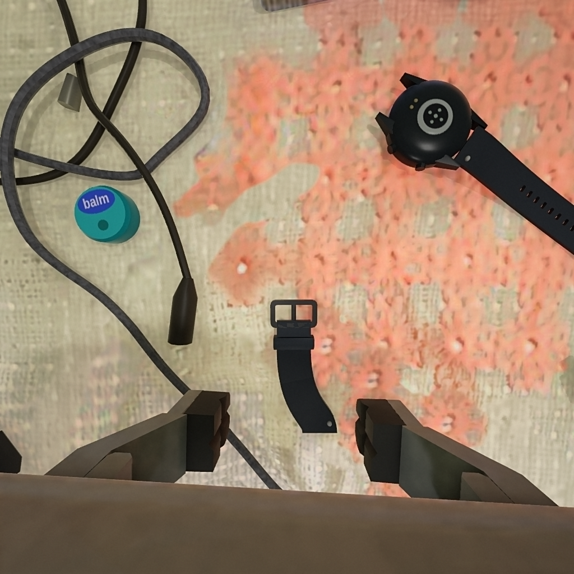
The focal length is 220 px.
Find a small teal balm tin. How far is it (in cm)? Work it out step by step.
Location: (119, 219)
Endpoints: (95, 240), (118, 191)
Apparent size = sqrt((118 - 95)^2 + (240 - 191)^2) = 54 px
True size ≈ 3.1 cm
Distance = focal length * true size / apparent size = 220 * 3.1 / 54 = 12.6 cm
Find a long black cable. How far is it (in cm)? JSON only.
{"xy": [132, 53], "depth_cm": 12.7}
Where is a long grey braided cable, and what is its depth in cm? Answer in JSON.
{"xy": [13, 115], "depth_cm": 12.4}
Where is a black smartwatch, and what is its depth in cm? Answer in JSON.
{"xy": [426, 105], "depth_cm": 12.1}
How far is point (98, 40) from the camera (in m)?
0.122
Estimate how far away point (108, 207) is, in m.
0.126
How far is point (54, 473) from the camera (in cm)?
4.4
